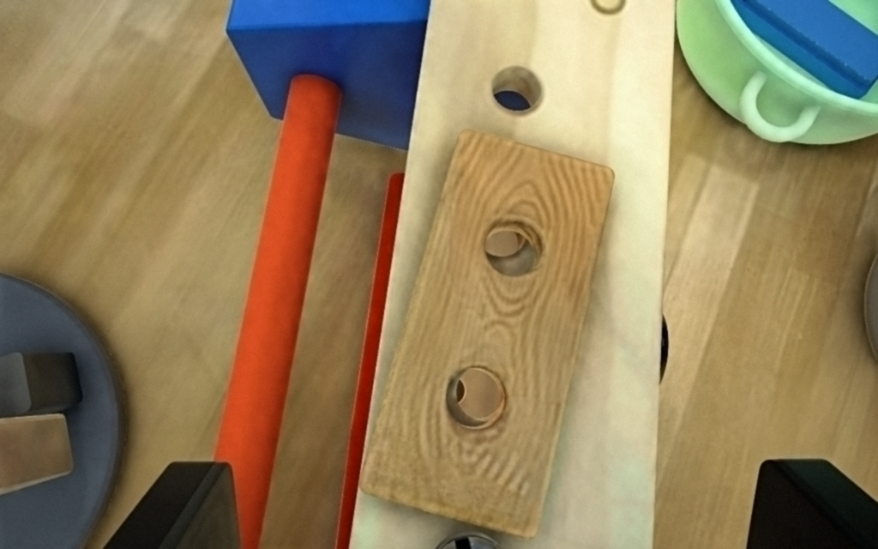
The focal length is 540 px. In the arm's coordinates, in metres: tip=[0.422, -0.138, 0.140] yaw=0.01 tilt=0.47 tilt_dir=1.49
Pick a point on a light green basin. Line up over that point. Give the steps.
Light green basin: at (779, 93)
Going straight down, the gripper lands at: (462, 457)
Offset right in the picture ≈ 0.151 m
Offset up in the picture ≈ 0.143 m
Picture right, in the arm's axes = (cos(yaw), sin(yaw)) = (cos(0.01), sin(0.01)) = (1.000, 0.010)
Picture up, in the arm's axes = (-sin(yaw), cos(yaw)) = (-0.010, 1.000)
Move = offset right · picture right + offset up · picture up = 0.151 · (1.000, 0.010) + 0.143 · (-0.010, 1.000) = (0.150, 0.145) m
Goal = tip + move = (0.422, -0.138) + (0.150, 0.145) = (0.572, 0.007) m
Length of the move = √(0.150² + 0.145²) = 0.209 m
Lined up before moving (within 0.02 m)? 0.209 ≥ 0.02, so no
